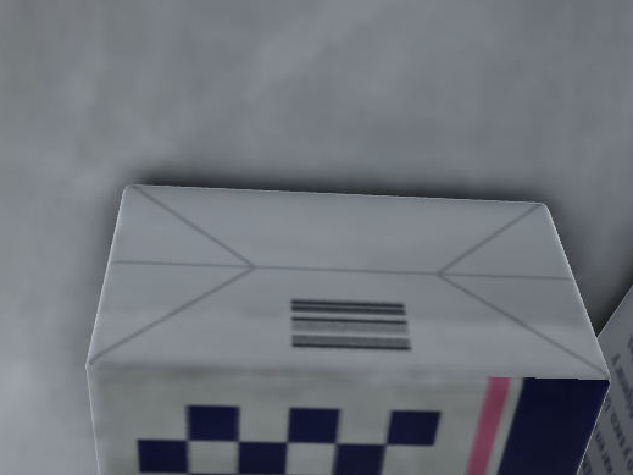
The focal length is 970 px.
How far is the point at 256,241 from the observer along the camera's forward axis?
0.130 m

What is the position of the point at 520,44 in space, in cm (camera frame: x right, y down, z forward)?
(2.7, -2.5, 13.1)

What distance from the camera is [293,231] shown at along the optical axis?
0.434ft

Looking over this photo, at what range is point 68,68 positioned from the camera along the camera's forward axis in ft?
0.429

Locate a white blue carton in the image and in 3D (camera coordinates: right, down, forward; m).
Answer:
(427,412), at (0.013, 0.021, 0.114)

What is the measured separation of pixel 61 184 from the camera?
0.141 meters

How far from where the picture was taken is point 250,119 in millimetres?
136

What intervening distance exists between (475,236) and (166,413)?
0.049 m

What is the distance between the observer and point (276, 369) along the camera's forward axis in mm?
110

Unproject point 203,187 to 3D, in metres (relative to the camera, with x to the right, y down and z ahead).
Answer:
(-0.016, -0.007, 0.142)

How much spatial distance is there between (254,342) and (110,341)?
16 mm

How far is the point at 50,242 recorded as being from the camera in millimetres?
146

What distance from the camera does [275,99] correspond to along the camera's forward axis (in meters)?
0.134
